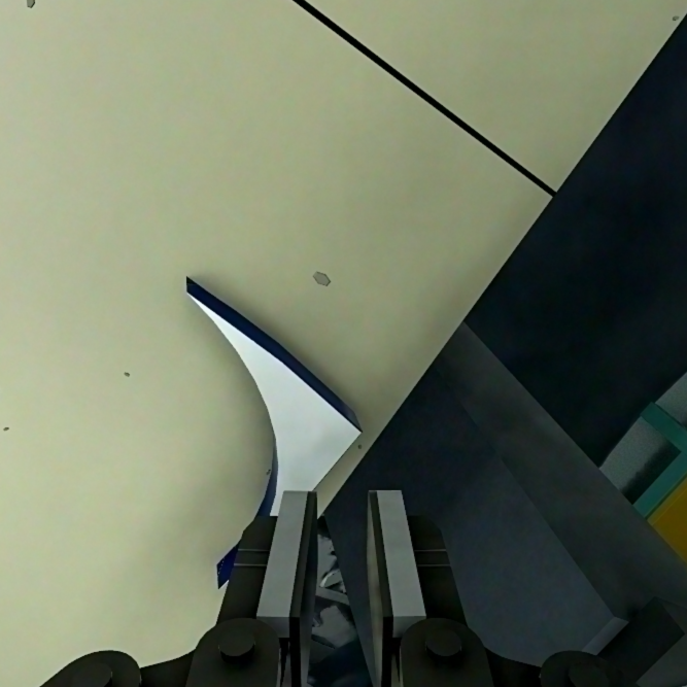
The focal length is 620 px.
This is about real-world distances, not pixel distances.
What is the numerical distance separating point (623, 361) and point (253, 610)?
4.327ft

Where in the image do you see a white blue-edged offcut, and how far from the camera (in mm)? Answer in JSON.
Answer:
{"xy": [307, 414], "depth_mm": 154}

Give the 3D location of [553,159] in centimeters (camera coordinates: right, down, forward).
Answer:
(5.1, -4.5, 14.8)

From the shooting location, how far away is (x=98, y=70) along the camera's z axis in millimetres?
117

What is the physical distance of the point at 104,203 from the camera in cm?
12.9

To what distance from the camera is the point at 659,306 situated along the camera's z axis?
123.6 centimetres

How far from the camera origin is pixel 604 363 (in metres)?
1.27

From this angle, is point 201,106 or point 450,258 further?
point 450,258

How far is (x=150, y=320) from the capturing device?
0.14 metres

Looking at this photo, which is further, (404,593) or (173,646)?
(173,646)

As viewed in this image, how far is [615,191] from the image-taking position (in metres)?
1.09

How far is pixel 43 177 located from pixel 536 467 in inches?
12.18

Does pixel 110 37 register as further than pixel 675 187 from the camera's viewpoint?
No

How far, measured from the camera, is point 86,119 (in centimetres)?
12.1

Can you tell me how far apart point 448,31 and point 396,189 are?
0.04 m

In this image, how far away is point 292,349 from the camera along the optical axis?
0.510ft

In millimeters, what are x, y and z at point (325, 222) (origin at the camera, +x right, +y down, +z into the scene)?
(-4, -28, 142)

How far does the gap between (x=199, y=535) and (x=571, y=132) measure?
0.475 ft
